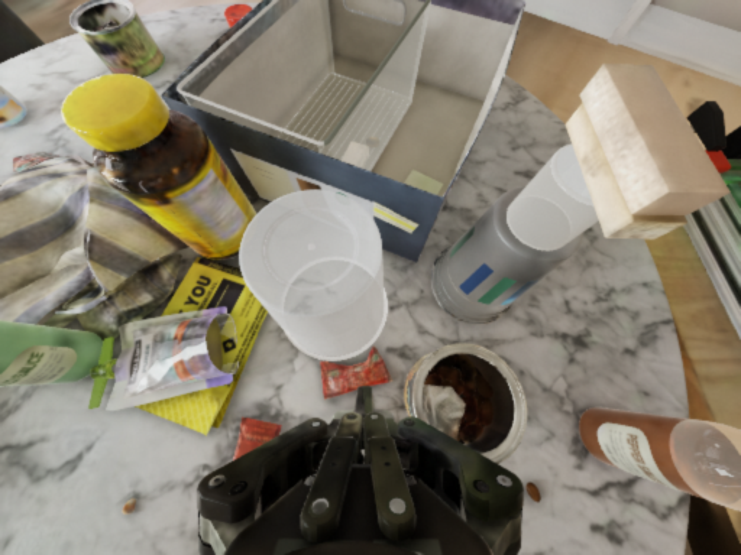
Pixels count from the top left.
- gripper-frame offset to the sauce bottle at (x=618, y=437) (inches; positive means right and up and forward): (+8, -2, +1)
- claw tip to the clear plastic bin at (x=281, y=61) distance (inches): 15
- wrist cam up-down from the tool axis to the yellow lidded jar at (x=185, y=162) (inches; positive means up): +7
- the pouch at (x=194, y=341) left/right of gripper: left
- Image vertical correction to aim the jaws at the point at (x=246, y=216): up
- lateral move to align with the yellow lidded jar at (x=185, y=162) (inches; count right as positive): -5
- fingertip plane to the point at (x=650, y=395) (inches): 3
